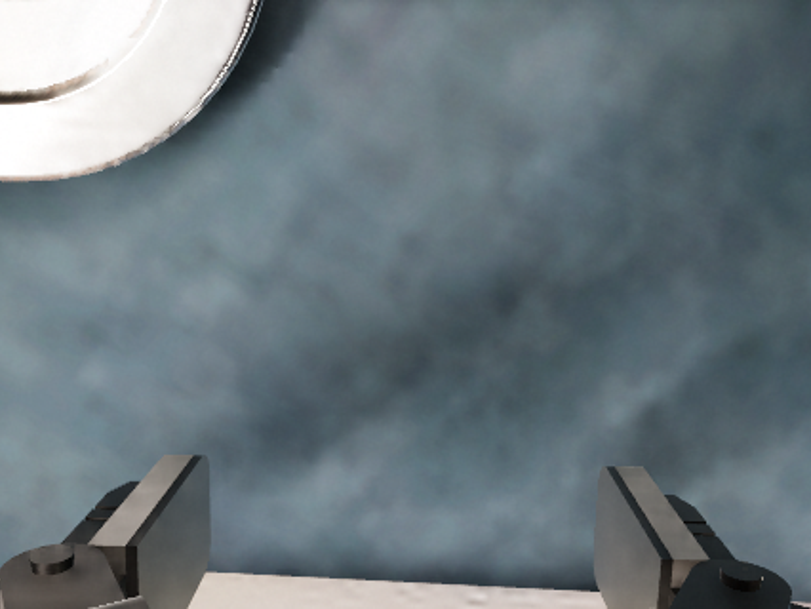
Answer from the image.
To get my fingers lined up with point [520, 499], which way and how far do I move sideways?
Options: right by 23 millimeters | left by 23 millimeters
right by 23 millimeters
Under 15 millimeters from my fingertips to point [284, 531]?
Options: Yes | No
No
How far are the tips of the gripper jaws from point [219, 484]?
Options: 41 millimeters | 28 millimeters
41 millimeters
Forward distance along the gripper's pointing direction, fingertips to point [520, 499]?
17 millimeters
